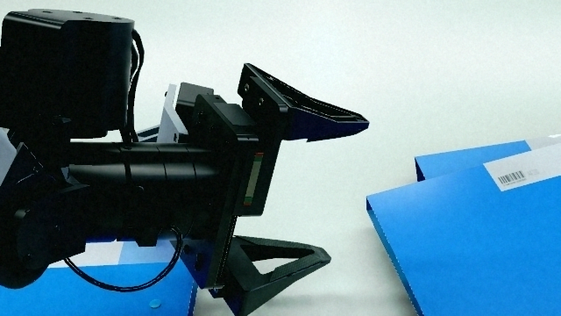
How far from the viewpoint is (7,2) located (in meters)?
1.122

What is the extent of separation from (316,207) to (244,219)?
0.184ft

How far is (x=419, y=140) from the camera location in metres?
0.822

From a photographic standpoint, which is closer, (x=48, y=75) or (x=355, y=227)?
(x=48, y=75)

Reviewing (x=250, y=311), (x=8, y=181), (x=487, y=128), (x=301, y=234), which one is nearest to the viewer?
(x=8, y=181)

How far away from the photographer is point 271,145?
55.1cm

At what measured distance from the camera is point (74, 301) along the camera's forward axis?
0.644m

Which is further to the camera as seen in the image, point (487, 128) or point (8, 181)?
point (487, 128)

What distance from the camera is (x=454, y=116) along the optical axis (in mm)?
852

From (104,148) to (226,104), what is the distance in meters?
0.080

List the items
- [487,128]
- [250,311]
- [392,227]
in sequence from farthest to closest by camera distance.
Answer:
[487,128] > [392,227] > [250,311]

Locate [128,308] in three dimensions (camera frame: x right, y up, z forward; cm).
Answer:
(-9.8, -9.7, 63.4)

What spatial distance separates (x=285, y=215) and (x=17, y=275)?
311 millimetres

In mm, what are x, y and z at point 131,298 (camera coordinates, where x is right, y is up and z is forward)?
(-98, -92, 641)

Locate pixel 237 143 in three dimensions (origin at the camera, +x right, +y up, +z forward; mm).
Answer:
(-24, 8, 543)

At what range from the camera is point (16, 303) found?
2.130 feet

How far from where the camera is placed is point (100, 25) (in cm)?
50.4

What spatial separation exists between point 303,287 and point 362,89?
278mm

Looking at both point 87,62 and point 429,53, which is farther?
point 429,53

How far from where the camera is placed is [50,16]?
0.498m

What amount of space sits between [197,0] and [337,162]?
368 mm

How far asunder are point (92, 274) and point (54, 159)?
0.615 ft

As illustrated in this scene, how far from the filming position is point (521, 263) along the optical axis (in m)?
0.638
